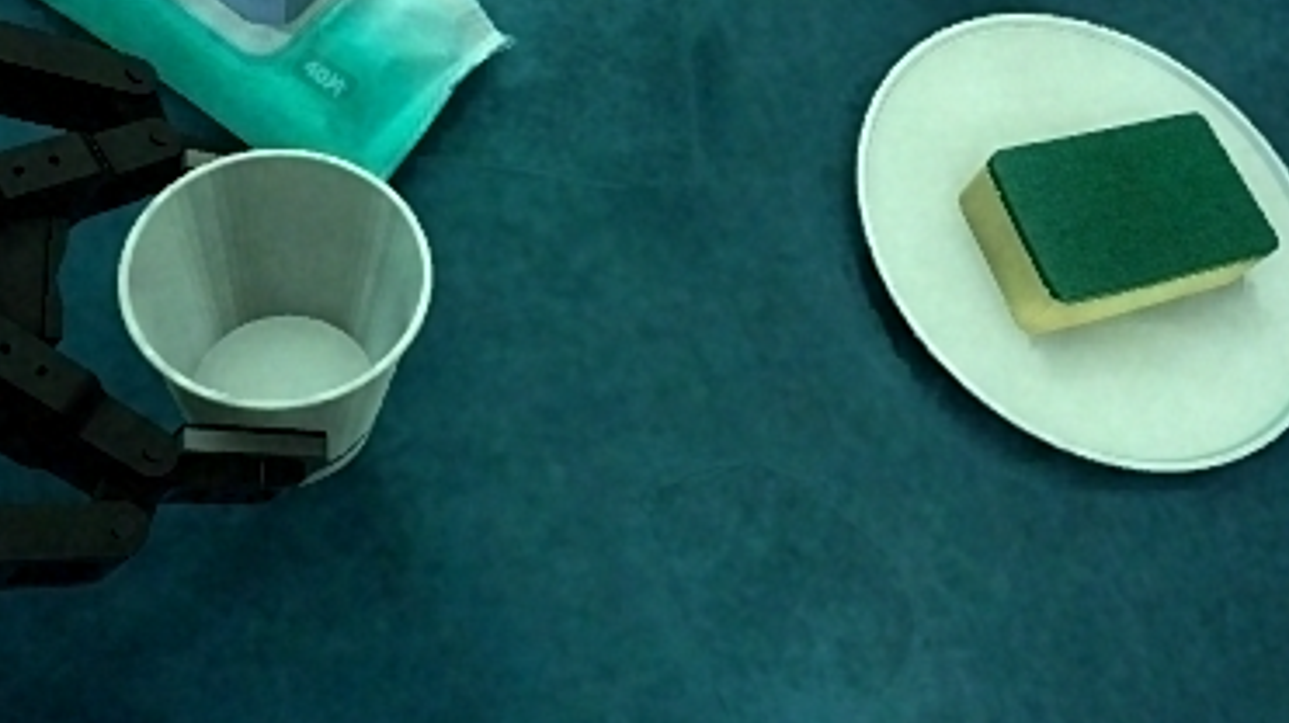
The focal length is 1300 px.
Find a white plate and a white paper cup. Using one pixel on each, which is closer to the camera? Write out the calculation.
White plate: at (1266, 331), depth ≈ 51.1 cm
White paper cup: at (206, 265), depth ≈ 35.6 cm
Compare the depths: 35.6 < 51.1
Closer: white paper cup
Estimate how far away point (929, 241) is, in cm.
49.9
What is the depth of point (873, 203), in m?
0.492
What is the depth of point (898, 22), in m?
0.561
